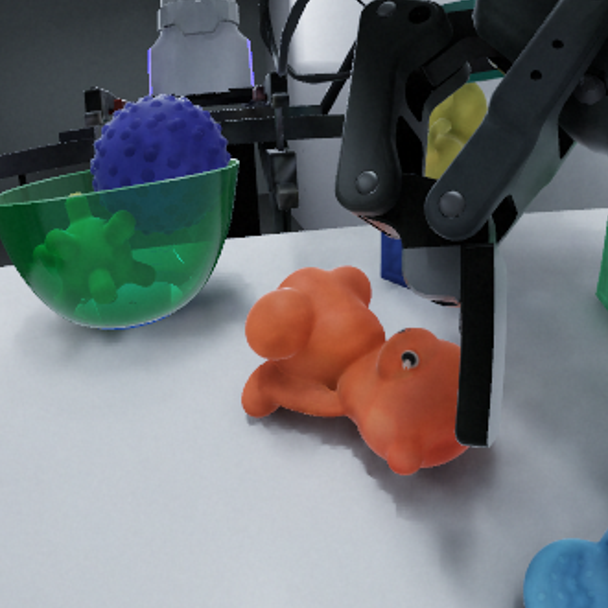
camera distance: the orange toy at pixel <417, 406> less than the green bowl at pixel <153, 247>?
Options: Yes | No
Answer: Yes
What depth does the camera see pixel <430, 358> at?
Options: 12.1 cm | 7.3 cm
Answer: 12.1 cm
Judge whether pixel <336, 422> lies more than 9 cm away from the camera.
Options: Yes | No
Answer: Yes
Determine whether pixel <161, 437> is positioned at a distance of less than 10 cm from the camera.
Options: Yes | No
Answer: No
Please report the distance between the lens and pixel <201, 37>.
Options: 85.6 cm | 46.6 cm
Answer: 46.6 cm
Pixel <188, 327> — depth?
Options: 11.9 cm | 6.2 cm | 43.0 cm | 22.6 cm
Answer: 22.6 cm
